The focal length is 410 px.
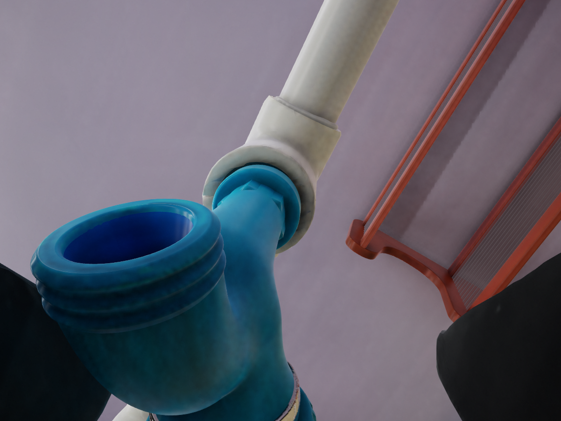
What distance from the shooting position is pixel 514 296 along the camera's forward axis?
0.216 feet

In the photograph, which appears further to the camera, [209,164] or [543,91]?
[209,164]

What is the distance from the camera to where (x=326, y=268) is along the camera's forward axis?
643 mm

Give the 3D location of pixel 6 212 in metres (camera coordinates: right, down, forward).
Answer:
(-0.499, 0.004, 0.758)

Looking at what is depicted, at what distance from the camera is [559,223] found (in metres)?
0.548

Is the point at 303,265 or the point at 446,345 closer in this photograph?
the point at 446,345

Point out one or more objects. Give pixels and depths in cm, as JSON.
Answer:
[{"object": "blue water faucet", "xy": [192, 326], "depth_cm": 4.4}]

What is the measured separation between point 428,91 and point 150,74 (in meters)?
0.402

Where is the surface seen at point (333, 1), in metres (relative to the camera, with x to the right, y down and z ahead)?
(0.019, -0.075, 0.147)

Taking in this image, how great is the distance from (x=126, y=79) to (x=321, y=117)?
0.565 m

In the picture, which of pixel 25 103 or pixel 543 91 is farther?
pixel 25 103

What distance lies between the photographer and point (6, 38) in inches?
26.08

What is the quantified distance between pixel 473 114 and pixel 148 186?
495 mm

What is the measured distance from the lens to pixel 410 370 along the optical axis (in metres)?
0.657

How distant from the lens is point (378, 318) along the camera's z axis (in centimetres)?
64.5

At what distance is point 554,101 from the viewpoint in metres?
0.511

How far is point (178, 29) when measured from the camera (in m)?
0.595

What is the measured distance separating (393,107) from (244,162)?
0.471m
